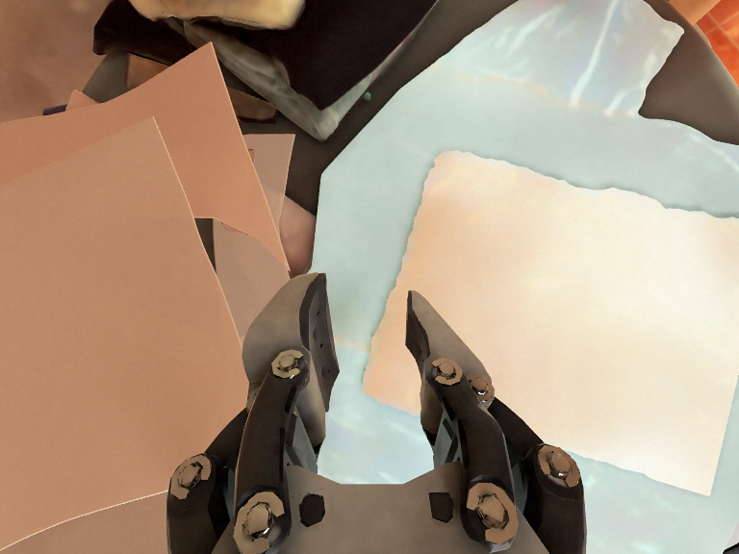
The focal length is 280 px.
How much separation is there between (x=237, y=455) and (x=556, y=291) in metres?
0.257

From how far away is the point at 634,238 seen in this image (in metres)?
0.239

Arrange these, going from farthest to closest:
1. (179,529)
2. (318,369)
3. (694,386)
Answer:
(694,386) > (318,369) > (179,529)

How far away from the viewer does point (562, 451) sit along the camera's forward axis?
2.76 inches

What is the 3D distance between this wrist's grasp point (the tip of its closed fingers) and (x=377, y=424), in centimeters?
16.5

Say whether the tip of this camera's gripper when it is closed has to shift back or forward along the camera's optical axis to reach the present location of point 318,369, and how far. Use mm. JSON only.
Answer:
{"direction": "back", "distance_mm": 22}

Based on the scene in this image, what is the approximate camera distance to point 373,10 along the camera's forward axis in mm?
196

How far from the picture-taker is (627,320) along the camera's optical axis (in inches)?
9.32

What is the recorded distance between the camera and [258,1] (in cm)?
18.0

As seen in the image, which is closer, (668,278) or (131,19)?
(668,278)

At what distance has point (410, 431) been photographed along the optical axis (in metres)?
0.243

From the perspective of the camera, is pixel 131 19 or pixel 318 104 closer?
pixel 318 104

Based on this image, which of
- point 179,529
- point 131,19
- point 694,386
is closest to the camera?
point 179,529

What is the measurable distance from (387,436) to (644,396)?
215mm

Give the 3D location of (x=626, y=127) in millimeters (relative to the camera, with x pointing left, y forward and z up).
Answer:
(-224, 246, 130)

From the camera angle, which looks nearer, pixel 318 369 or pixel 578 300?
pixel 318 369

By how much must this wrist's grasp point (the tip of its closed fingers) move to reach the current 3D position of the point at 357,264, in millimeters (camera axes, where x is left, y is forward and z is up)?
(11, 120, 19)

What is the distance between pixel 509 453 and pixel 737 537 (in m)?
0.893

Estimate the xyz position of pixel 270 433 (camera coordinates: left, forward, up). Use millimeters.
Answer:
(22, 62, -34)

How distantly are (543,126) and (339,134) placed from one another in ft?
0.600

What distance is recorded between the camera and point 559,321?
0.785 feet

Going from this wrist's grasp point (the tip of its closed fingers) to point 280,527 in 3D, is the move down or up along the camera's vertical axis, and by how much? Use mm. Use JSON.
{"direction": "down", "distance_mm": 37}

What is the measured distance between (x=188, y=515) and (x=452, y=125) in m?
0.292

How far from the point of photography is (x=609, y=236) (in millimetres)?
241

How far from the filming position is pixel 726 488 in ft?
0.753

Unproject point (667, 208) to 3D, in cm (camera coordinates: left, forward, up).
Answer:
(-25.5, 24.2, 5.9)

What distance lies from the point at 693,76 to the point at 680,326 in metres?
0.224
